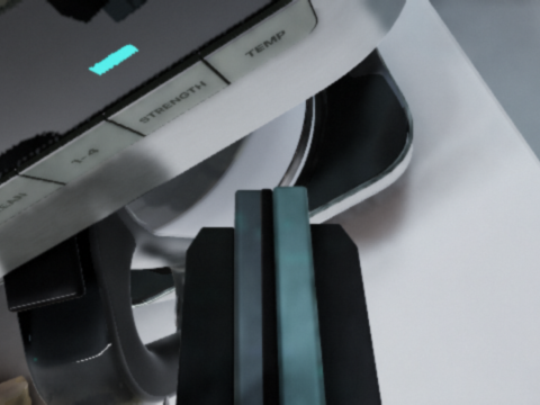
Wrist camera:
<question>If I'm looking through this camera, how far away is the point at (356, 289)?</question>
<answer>Along the camera's viewing axis, the point at (356, 289) is 7.6 cm out.</answer>
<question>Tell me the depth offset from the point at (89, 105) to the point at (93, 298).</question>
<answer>Relative to the point at (89, 105), the point at (93, 298) is further back by 8.5 cm.</answer>
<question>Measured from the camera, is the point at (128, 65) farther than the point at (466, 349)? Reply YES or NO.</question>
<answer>NO</answer>
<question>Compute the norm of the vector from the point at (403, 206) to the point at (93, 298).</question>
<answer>Measured point to point, the point at (403, 206) and the point at (93, 298) are 21.8 cm apart.</answer>
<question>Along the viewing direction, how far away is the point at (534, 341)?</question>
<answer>From where the picture was taken, the point at (534, 341) is about 31.4 cm away.</answer>
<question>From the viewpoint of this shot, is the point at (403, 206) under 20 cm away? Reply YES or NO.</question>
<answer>NO</answer>
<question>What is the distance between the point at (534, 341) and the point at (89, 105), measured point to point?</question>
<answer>The distance separating the point at (534, 341) and the point at (89, 105) is roughly 30.5 cm.</answer>
